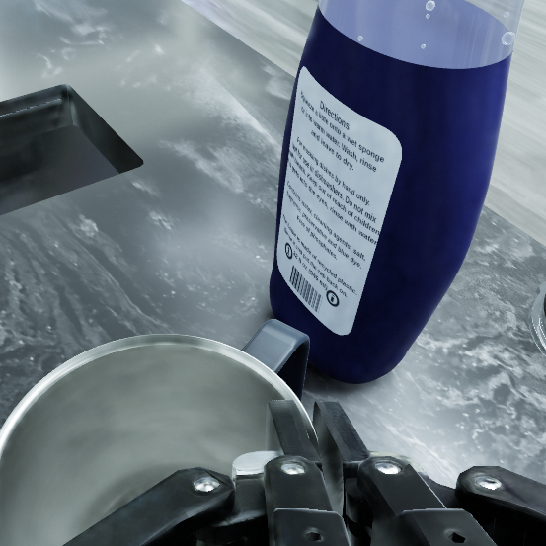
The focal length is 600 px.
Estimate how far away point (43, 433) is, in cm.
18.4
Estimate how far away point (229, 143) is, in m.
0.47
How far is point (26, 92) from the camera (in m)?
0.52
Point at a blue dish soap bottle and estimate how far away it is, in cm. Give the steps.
Location: (398, 204)
Edge pixels: (297, 72), (502, 114)
Size in the image = sqrt((502 - 297)^2 + (114 - 72)^2) = 209 px
Physical size: about 8.1 cm
Depth = focal length * physical size / size in the image = 600 * 8.1 / 209 = 23.3 cm
